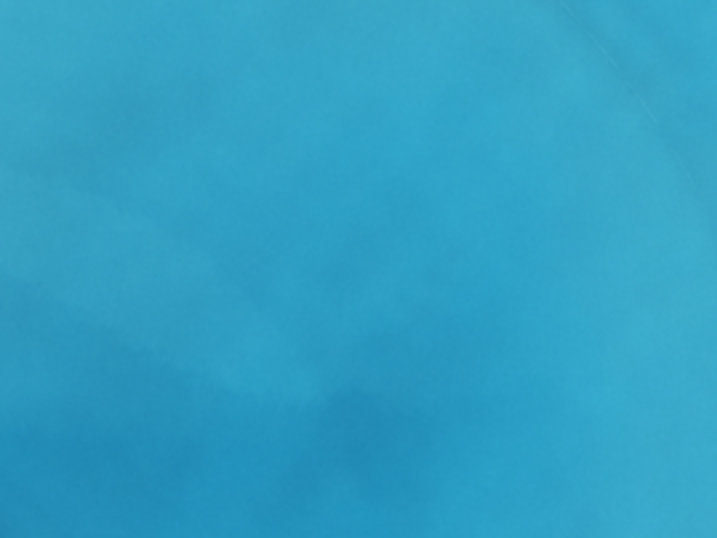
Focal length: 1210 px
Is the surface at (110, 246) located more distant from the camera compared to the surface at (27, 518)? no
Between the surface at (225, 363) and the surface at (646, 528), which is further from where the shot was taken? the surface at (225, 363)
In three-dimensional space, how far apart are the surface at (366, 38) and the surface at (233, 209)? approx. 0.9 inches
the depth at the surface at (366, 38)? approx. 3.2 inches
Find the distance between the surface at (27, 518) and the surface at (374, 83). approx. 3.1 inches
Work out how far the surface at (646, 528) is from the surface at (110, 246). approx. 2.1 inches
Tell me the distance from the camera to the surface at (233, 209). approx. 3.9 inches
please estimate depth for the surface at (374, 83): approx. 3.3 inches
